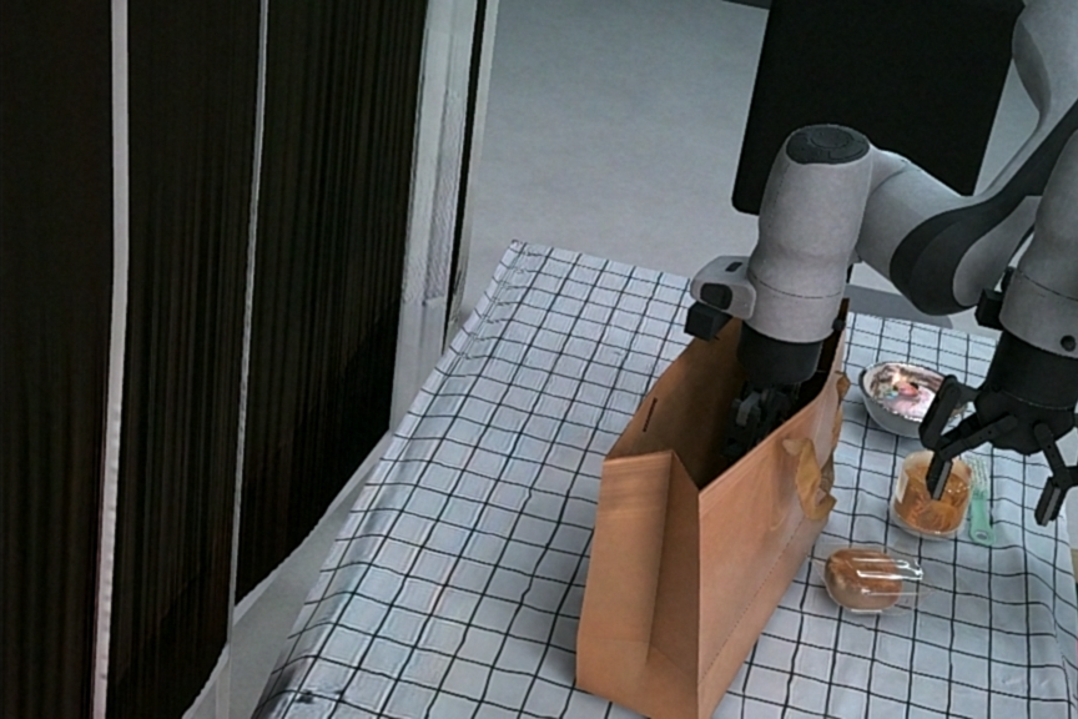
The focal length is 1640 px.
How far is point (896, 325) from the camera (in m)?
2.21
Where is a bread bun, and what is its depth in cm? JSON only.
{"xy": [877, 578], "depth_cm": 163.8}
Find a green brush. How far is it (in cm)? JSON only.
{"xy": [975, 528], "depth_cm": 181.1}
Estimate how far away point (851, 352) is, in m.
2.12
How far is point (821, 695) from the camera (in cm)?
154.3
